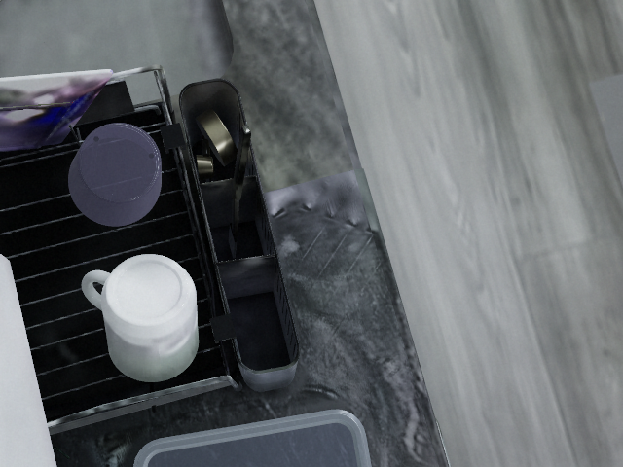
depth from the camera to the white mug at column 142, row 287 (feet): 3.1
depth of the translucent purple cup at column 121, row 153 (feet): 3.2
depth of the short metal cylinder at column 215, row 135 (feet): 3.5
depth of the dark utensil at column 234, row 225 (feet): 3.4
